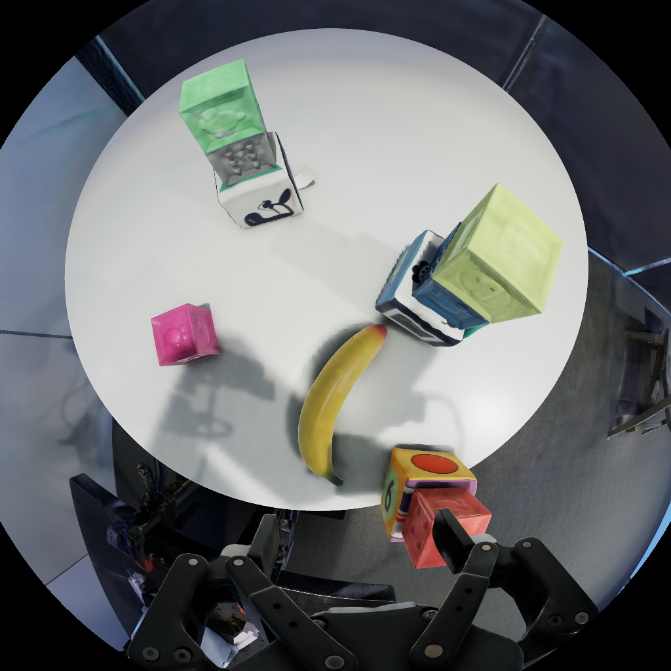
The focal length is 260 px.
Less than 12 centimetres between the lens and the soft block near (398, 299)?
no
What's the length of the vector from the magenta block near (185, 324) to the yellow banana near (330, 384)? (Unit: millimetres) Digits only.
160
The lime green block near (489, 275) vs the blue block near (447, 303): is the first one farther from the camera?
no
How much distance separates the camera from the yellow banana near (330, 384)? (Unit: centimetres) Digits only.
25.0
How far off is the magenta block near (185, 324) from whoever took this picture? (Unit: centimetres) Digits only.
24.1
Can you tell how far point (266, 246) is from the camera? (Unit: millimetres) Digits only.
296
